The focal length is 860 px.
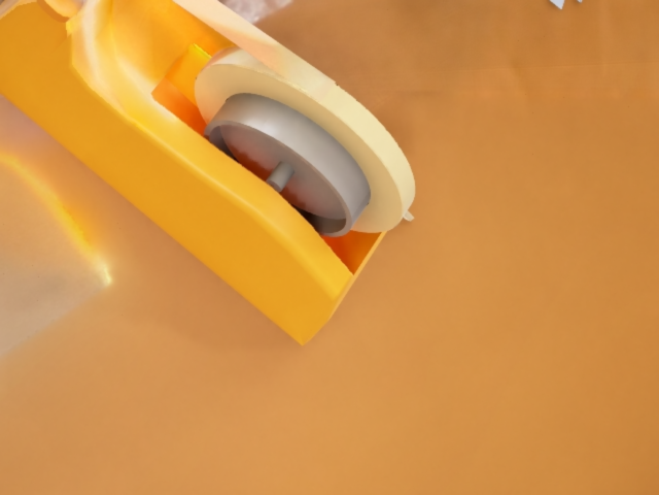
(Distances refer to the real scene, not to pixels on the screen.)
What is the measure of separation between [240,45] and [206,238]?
11.0 cm

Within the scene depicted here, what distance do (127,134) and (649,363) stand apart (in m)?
0.401

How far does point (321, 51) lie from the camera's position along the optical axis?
1.521 ft

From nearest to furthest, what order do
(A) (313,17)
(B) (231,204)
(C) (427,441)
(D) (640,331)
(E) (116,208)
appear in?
(B) (231,204) < (E) (116,208) < (A) (313,17) < (C) (427,441) < (D) (640,331)

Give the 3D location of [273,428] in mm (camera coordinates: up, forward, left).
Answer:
(-93, 442, 29)

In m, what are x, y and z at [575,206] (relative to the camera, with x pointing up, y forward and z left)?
(0.026, 0.557, -0.160)

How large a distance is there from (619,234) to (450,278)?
0.482 ft

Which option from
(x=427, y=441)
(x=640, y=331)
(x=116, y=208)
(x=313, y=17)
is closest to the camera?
(x=116, y=208)

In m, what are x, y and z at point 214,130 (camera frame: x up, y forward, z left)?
(0.051, 0.371, 0.050)

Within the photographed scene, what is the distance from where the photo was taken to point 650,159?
595 mm

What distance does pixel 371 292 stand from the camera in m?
0.475

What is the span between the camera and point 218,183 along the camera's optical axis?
0.361 metres

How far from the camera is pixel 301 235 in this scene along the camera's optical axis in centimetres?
37.4

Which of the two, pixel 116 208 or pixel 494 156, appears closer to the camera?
pixel 116 208

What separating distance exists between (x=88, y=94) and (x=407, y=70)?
205 mm

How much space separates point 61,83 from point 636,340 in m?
0.416

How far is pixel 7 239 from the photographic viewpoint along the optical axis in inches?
14.93

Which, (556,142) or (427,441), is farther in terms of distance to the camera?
(556,142)

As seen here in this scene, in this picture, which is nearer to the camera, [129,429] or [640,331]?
[129,429]

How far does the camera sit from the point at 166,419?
414 mm

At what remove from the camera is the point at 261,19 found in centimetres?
44.6

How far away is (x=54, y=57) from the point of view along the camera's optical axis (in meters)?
0.345
